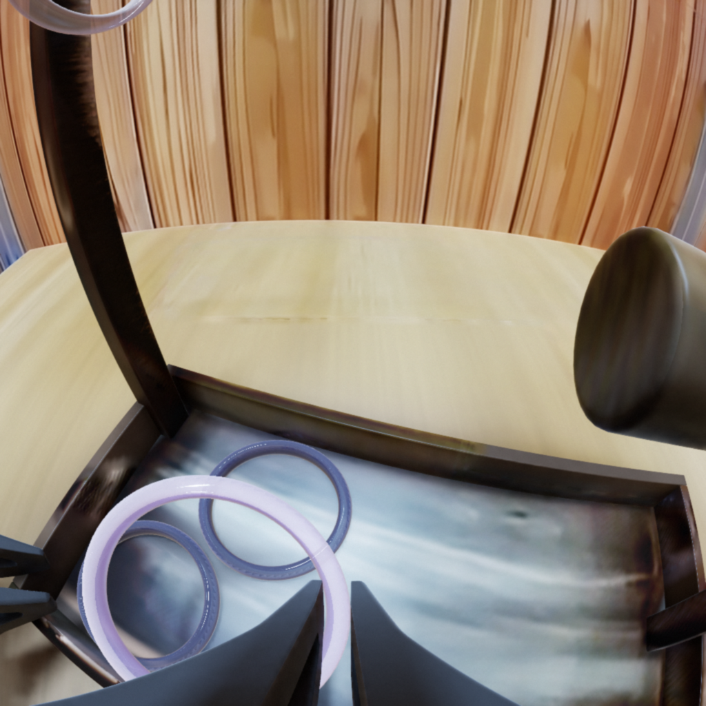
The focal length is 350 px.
Question: Relative to the TCP, is the dark slate-blue bangle at pixel <202, 634> off to the right? (Y/N)
Answer: N

Question: How much farther forward along the approach axis is the dark slate-blue bangle at pixel <202, 634> than the fingertips?
Answer: roughly 17 millimetres

